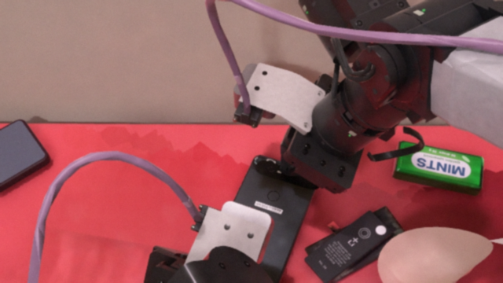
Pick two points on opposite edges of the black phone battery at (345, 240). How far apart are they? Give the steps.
Actual span ≈ 8.8 cm
Opposite edges: (310, 268), (376, 216)
Span in pixels = √((376 - 310)² + (268 - 216)²) = 84 px
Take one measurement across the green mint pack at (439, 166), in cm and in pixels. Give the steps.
Actual span ≈ 4.4 cm
Opposite edges: (435, 187), (443, 148)
Span in pixels = √((443 - 435)² + (187 - 148)²) = 40 px
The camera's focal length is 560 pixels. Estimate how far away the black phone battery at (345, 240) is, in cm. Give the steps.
Distance from the camera = focal length × actual span / span in pixels = 560 × 8.8 / 84 = 58.7 cm
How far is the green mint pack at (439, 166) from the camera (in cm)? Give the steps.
Distance from the camera = focal length × actual span / span in pixels = 560 × 4.4 / 40 = 61.6 cm
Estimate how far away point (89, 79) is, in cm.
62.7
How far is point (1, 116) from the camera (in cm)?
68.9
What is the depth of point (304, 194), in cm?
59.0
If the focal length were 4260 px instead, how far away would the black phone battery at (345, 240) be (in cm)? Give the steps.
Distance from the camera = focal length × actual span / span in pixels = 4260 × 8.8 / 84 = 446.3 cm
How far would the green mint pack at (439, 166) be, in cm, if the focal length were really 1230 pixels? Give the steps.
Distance from the camera = focal length × actual span / span in pixels = 1230 × 4.4 / 40 = 135.3 cm
